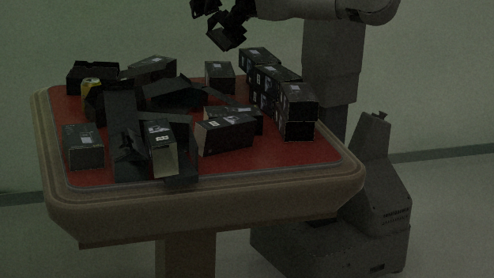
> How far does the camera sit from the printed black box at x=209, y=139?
2.35 meters
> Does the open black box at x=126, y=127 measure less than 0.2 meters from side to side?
Yep
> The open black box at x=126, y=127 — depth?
2.35 meters
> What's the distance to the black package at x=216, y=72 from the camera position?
2.89 meters
